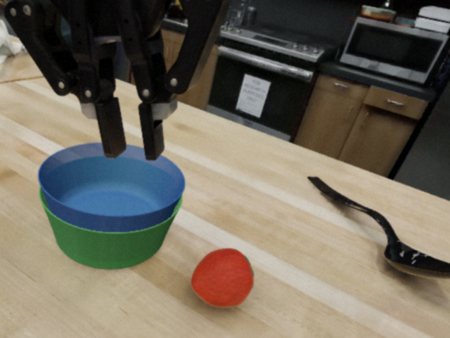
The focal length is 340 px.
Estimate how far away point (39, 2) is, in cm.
20.1
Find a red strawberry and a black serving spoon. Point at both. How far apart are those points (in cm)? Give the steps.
Red strawberry: at (211, 285), depth ~ 23.9 cm
Black serving spoon: at (410, 260), depth ~ 34.8 cm
Offset across the image ~ 21.3 cm
Depth offset = 34.8 - 23.9 = 10.9 cm
Distance = sqrt(offset across the image**2 + depth offset**2) = sqrt(21.3**2 + 10.9**2) = 23.9 cm
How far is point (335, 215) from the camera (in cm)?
40.9
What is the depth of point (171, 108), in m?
0.210
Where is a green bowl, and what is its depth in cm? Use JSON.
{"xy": [121, 257], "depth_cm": 26.7}
